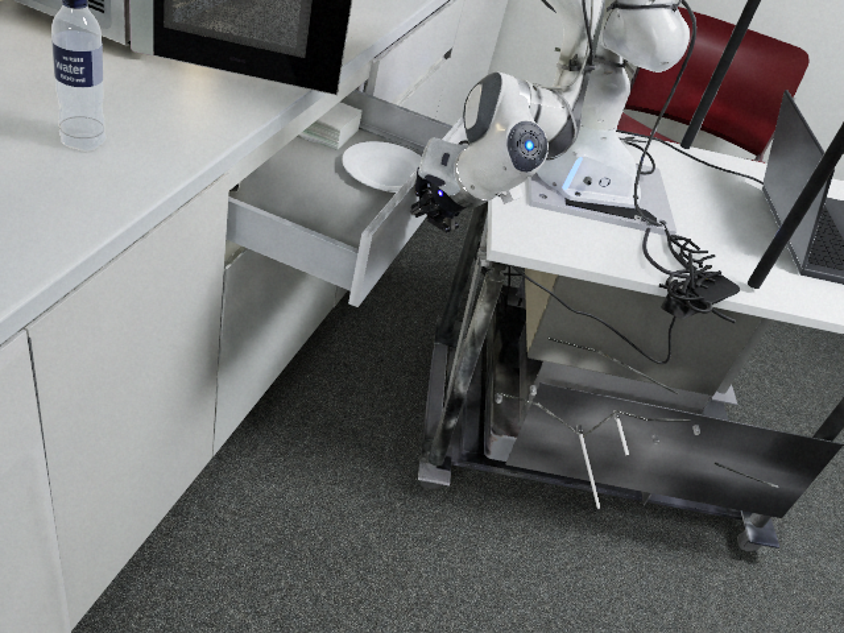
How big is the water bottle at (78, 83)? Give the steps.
Physical size ≈ 19.7 cm
Endpoints: (75, 9), (81, 150)
Size in pixels = sqrt((81 - 75)^2 + (150 - 9)^2) = 141 px
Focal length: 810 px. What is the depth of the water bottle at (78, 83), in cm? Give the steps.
Depth = focal length * physical size / size in pixels = 810 * 19.7 / 141 = 113.2 cm
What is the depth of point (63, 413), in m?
1.113
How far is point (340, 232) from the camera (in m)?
1.492
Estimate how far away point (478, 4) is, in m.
2.396
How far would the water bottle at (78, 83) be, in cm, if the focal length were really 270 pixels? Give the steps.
Depth = focal length * physical size / size in pixels = 270 * 19.7 / 141 = 37.7 cm
